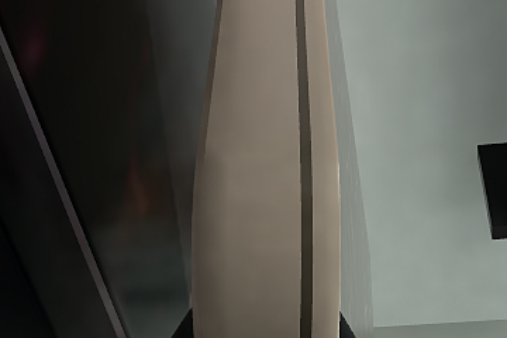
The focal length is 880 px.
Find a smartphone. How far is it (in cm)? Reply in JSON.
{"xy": [272, 211], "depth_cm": 6.3}
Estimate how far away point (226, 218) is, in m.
0.063
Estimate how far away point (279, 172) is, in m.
0.064
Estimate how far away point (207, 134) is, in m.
0.069
